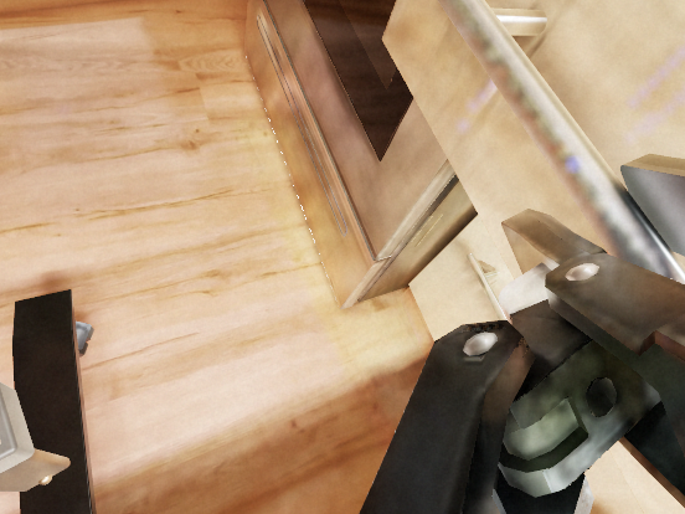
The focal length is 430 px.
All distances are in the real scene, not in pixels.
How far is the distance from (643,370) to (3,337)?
0.916m

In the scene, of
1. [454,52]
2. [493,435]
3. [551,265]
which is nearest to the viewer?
[493,435]

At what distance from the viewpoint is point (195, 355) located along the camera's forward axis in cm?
80.8

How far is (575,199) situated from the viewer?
0.104m

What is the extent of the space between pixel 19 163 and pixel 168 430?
0.589 meters

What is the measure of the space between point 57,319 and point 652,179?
2.602 feet

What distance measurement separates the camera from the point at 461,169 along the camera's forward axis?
194 millimetres

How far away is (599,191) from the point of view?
0.098 meters

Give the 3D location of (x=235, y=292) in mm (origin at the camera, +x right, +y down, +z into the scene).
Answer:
(-199, 58, 867)

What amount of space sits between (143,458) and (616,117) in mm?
803

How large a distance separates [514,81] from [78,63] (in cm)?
116.8

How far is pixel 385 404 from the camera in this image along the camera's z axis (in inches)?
33.42

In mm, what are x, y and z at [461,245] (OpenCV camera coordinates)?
(193, -25, 657)

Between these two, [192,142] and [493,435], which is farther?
[192,142]

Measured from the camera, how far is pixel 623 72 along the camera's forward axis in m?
0.113

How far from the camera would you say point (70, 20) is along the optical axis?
3.396 ft

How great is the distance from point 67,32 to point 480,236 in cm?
108.0

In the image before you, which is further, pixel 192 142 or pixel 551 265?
pixel 192 142

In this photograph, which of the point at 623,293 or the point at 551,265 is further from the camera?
the point at 551,265

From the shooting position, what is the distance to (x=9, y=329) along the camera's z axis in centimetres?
76.3

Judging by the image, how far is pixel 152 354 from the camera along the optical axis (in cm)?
79.4

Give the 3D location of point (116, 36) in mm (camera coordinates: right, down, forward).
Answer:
(-554, -559, 1048)

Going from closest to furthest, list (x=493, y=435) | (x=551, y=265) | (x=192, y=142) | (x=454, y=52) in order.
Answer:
(x=493, y=435) → (x=551, y=265) → (x=454, y=52) → (x=192, y=142)
